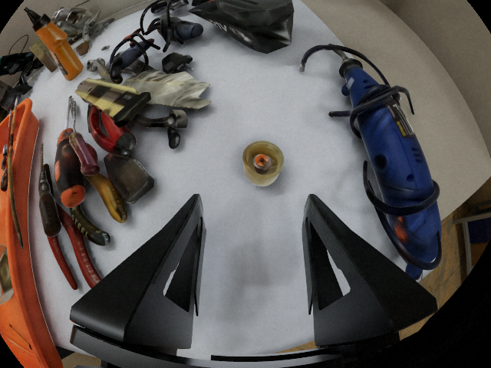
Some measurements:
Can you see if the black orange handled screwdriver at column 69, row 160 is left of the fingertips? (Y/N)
Y
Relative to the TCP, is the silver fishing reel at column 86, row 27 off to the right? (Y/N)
N
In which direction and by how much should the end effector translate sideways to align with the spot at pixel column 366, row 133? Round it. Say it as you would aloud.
ten centimetres right
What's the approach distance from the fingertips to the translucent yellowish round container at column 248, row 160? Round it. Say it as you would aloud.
six centimetres
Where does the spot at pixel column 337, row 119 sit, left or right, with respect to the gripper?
right
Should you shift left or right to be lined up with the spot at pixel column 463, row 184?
right
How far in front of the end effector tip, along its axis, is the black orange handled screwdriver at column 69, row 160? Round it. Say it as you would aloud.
four centimetres
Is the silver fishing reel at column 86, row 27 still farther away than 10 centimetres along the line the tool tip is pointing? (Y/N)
Y
